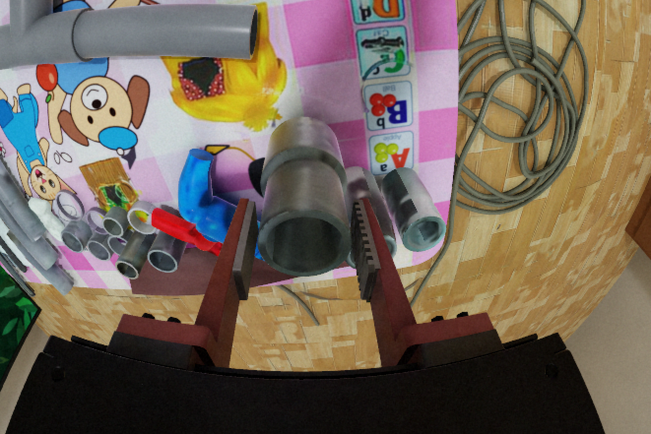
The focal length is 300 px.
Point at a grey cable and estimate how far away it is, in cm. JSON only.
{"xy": [530, 175], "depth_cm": 57.5}
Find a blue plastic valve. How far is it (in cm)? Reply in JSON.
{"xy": [200, 224], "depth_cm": 21.4}
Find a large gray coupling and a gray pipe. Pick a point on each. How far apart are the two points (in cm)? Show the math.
Large gray coupling: pixel (318, 182), depth ≈ 12.4 cm
Gray pipe: pixel (167, 22), depth ≈ 14.0 cm
Difference across the image ≈ 11.8 cm
Depth difference = 14.0 - 12.4 = 1.6 cm
Distance = √(difference across the image² + depth difference²) = √(11.8² + 1.6²) = 11.9 cm
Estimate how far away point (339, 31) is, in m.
0.175
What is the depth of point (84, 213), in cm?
24.8
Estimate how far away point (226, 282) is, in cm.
9.0
